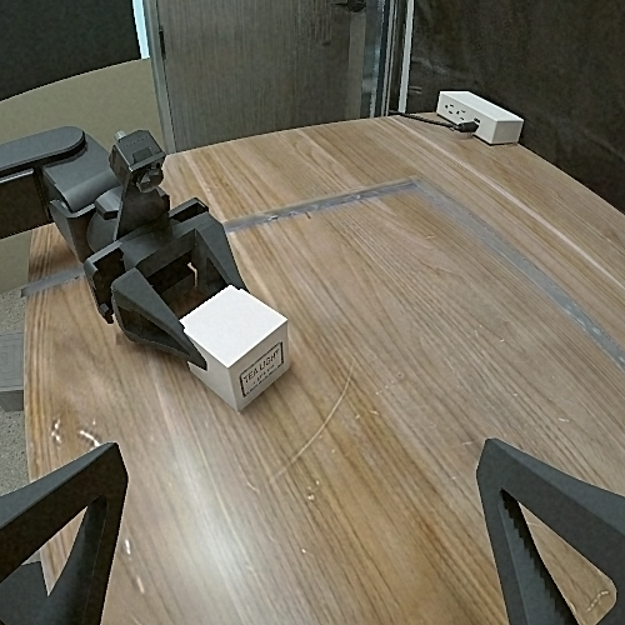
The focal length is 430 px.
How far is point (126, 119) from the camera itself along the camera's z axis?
1.44 meters

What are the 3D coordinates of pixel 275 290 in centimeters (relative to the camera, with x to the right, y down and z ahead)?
(-3.1, -1.9, 36.2)

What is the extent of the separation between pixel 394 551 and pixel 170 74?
1.77 meters

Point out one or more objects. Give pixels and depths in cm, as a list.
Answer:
- white power outlet box (488, 123): 59.0 cm
- small white box (256, 354): 26.0 cm

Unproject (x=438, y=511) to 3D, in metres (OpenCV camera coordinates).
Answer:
(0.076, 0.119, 0.231)

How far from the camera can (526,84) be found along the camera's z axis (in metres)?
0.56

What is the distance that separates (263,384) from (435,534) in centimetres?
14.8

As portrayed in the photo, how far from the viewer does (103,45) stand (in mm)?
1222

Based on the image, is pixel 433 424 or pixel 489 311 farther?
pixel 489 311

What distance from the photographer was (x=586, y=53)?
1.426 feet

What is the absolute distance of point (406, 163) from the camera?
1.775 feet

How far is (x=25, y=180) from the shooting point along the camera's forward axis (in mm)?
293

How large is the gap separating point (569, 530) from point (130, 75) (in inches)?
68.11

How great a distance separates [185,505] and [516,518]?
200 millimetres

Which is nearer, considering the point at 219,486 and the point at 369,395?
the point at 219,486

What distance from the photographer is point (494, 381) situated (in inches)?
11.74

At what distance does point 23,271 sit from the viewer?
1.61 metres

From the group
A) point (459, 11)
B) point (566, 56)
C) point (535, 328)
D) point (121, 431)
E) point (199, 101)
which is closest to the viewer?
point (121, 431)
